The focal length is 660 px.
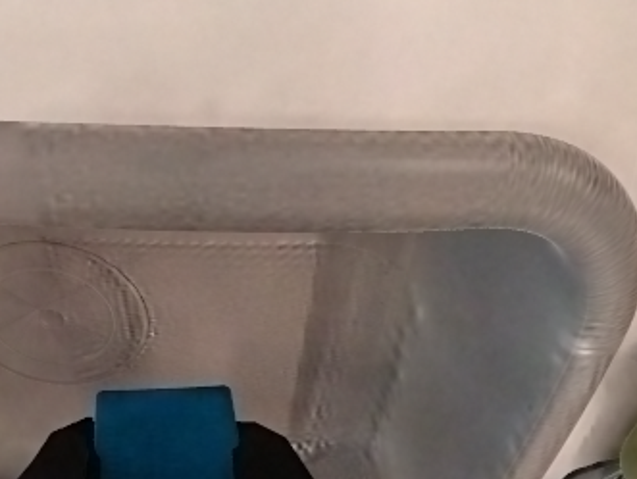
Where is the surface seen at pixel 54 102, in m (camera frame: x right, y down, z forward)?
(-0.032, -0.016, 0.075)

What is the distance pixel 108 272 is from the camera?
172 mm

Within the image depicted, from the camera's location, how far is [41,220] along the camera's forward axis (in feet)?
0.259

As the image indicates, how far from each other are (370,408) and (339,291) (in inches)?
2.11

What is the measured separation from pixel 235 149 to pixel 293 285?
0.359ft

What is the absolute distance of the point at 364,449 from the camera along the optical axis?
0.743ft

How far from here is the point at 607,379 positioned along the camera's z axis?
132 millimetres

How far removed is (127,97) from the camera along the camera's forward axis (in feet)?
0.250

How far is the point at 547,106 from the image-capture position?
8.9 cm

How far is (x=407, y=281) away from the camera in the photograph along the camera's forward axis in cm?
18.9

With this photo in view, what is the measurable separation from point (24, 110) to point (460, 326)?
12.0 cm

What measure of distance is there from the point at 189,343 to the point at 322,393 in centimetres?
5.0

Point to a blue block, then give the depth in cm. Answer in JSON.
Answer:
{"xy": [149, 445], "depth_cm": 12.5}

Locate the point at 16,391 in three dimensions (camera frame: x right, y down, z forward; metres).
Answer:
(-0.095, 0.053, 0.196)

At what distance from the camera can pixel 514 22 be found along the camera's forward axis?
0.264ft
